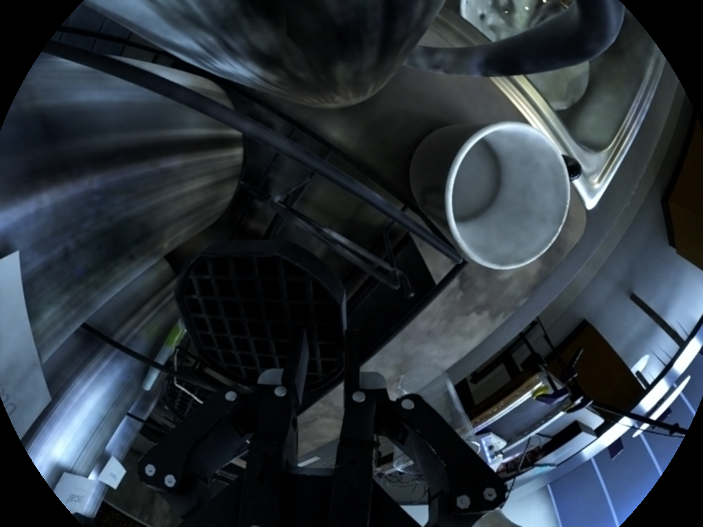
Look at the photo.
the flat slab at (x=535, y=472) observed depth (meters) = 0.61
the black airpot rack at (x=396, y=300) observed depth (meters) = 0.17
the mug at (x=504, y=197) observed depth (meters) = 0.18
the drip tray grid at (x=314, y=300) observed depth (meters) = 0.13
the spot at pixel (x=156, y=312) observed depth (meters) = 0.19
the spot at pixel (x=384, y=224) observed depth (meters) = 0.22
